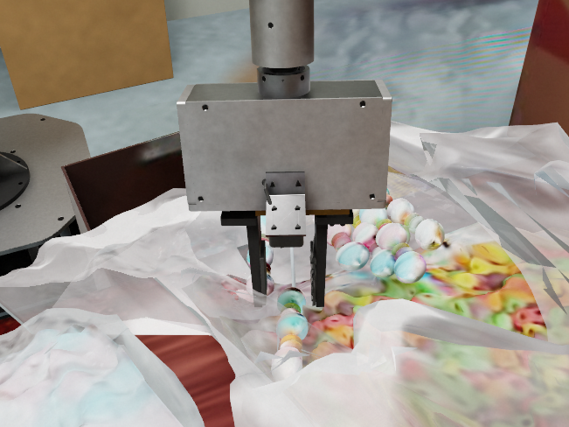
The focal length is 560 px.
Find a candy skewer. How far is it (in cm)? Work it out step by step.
Location: (405, 257)
Endpoints: (382, 249), (406, 233)
Apparent span = sqrt((406 - 382)^2 + (249 - 233)^2) = 29 px
Real span ≈ 2.6 cm
Distance = focal length * real span / apparent span = 560 * 2.6 / 29 = 50.2 cm
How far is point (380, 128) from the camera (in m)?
0.376
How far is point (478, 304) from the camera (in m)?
0.486
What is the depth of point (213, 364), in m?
0.510
